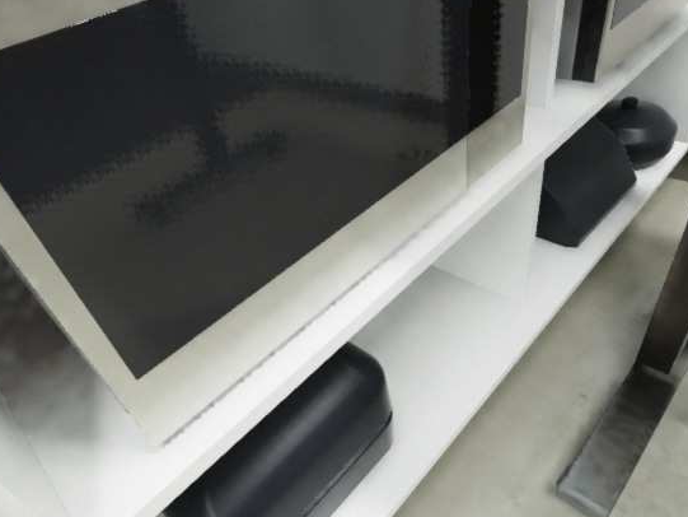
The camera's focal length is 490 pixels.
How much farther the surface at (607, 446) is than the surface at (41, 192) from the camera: 19.7 inches.
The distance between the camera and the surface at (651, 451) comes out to 31.5 inches.
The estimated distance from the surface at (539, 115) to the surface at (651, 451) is 22.5 inches.
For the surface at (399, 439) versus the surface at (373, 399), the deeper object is the surface at (399, 439).
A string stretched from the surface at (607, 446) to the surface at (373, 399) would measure 15.3 inches.
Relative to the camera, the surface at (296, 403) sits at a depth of 22.8 inches.
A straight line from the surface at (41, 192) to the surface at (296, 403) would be 16.2 inches long.
